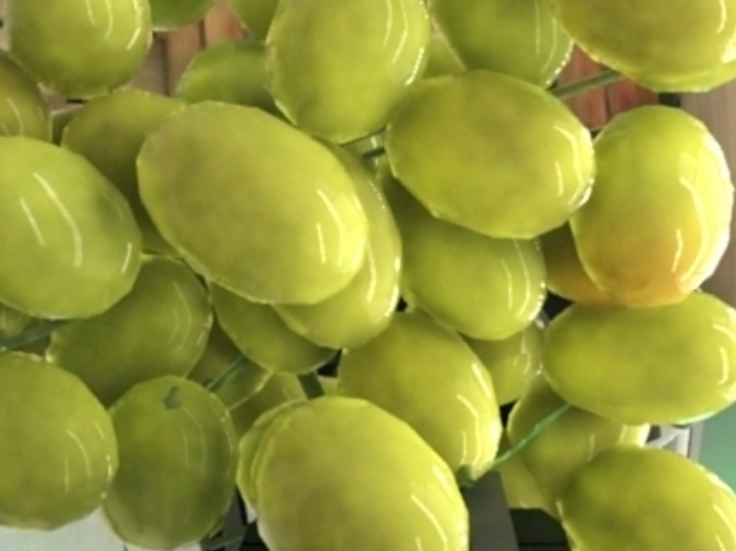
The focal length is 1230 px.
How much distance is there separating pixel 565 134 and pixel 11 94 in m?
0.070

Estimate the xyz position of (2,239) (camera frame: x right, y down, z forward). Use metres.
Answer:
(-0.039, -0.004, 0.133)

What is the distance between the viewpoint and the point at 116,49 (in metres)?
0.156

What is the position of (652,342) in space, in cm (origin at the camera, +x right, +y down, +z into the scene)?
(3.6, 0.8, 15.4)

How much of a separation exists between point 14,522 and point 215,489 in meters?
0.026

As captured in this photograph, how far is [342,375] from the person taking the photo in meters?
0.158

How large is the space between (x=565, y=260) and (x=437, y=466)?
0.151ft

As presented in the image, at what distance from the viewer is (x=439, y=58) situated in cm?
17.5

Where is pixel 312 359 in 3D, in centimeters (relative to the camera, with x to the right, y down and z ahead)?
(-0.7, 1.1, 16.3)

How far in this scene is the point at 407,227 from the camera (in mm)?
155

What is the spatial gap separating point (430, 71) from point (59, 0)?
0.053m

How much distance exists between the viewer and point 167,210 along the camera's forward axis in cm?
12.9

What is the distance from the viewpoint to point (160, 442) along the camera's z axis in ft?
0.487

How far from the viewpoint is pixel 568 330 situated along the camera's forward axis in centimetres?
16.1

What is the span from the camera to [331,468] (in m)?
0.116

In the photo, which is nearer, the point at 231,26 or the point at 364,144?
the point at 364,144

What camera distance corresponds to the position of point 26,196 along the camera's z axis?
0.436 ft

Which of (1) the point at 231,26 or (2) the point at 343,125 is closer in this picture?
(2) the point at 343,125

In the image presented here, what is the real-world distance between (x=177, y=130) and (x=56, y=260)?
2.1 centimetres

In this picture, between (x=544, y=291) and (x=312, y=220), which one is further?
(x=544, y=291)

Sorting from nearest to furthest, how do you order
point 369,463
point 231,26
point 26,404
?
point 369,463 → point 26,404 → point 231,26

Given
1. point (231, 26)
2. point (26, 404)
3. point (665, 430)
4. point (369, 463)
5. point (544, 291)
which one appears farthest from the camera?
point (231, 26)

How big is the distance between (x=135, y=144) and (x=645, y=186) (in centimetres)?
6.1
